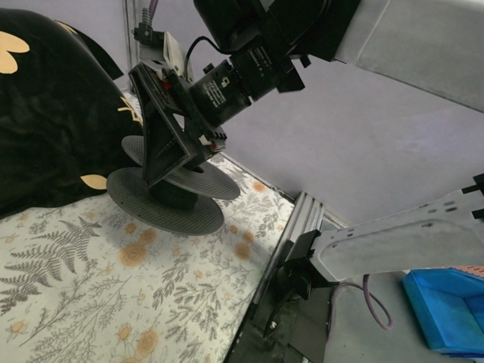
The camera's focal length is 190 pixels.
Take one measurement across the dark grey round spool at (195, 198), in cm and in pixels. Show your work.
True size ~ 16.5 cm
Edges: (118, 205), (239, 195)
Size in the image = sqrt((239 - 118)**2 + (205 - 195)**2) = 121 px
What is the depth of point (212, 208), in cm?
37.5
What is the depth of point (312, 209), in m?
0.604
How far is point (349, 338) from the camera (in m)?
0.388
